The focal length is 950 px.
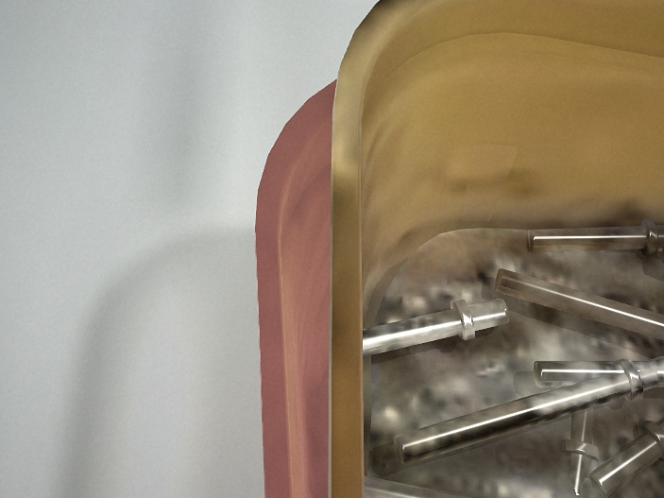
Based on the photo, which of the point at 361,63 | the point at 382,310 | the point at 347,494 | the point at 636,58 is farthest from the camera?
the point at 382,310

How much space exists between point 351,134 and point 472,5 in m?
0.03

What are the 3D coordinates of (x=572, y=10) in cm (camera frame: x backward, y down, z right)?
(-13.9, -3.5, 3.6)

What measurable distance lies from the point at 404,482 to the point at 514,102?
0.06 metres

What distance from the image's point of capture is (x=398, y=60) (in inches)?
5.30

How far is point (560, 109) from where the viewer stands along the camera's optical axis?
155mm

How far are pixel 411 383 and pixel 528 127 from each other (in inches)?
1.88

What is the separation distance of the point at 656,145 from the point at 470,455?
62mm

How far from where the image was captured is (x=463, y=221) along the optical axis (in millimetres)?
180

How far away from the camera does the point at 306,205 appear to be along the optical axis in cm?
15.1

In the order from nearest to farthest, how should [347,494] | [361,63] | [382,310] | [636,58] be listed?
[347,494]
[361,63]
[636,58]
[382,310]

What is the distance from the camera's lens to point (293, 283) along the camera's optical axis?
151 millimetres

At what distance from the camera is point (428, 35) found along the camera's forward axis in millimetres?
136

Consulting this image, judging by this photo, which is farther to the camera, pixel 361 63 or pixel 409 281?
pixel 409 281

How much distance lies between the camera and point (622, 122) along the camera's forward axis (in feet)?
0.51

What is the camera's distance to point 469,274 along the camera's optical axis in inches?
6.58

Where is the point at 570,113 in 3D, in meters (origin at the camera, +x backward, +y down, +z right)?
(-0.155, -0.022, 0.040)

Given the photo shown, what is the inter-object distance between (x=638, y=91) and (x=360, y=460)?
8.5cm

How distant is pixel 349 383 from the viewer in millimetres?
100

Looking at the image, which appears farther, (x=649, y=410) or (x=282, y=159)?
(x=649, y=410)

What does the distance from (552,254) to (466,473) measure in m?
0.04

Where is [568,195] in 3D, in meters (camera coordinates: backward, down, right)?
(-0.173, -0.010, 0.044)

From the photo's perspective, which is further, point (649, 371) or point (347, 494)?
point (649, 371)
